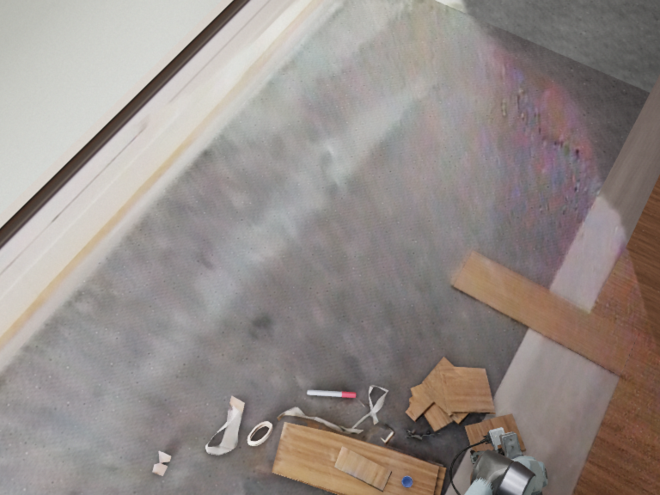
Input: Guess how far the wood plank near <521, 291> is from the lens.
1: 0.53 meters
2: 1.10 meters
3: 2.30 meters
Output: 3
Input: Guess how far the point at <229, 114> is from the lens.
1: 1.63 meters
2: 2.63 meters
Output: 2
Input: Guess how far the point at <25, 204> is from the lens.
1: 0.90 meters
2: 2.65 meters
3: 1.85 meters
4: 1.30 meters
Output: 3
